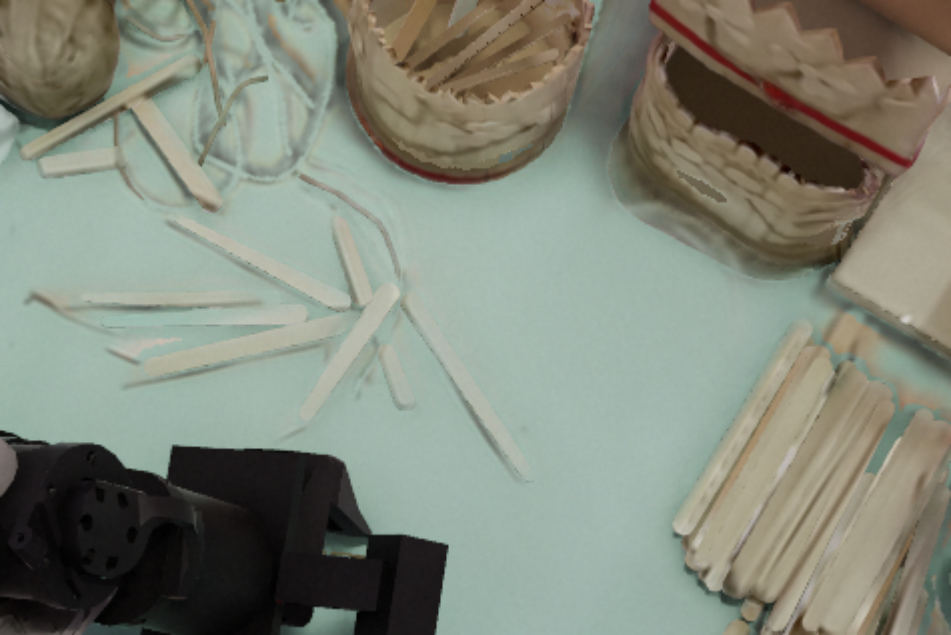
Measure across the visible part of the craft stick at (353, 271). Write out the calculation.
Real span ≈ 4.4 cm
Edge pixels: (335, 216), (365, 306)
Span in pixels = √((365 − 335)² + (306 − 216)²) = 95 px
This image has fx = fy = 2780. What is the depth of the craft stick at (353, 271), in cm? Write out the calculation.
Depth = focal length × real span ÷ span in pixels = 2780 × 4.4 ÷ 95 = 128.8 cm
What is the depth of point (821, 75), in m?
1.09
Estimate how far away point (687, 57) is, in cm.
126.5
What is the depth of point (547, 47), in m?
1.27
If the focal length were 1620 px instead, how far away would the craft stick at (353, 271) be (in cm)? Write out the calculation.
Depth = focal length × real span ÷ span in pixels = 1620 × 4.4 ÷ 95 = 75.0 cm
